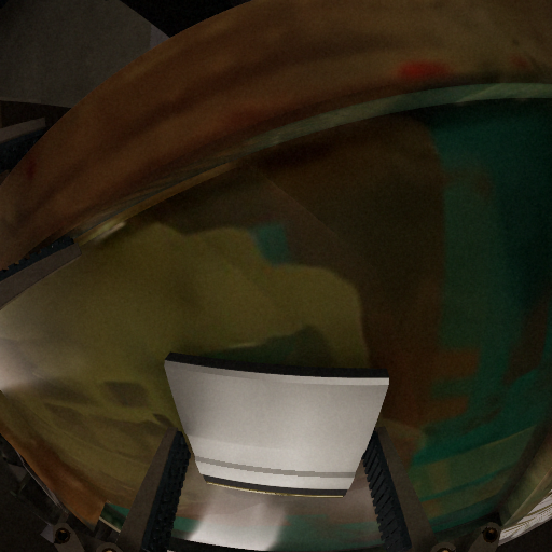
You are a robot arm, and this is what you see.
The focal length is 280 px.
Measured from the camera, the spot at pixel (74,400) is 132 millimetres away.
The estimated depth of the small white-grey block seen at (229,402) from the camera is 93 millimetres.
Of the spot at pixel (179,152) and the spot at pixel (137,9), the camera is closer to the spot at pixel (179,152).
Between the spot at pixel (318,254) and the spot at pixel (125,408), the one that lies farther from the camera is the spot at pixel (125,408).
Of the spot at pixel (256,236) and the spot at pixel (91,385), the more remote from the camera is the spot at pixel (91,385).
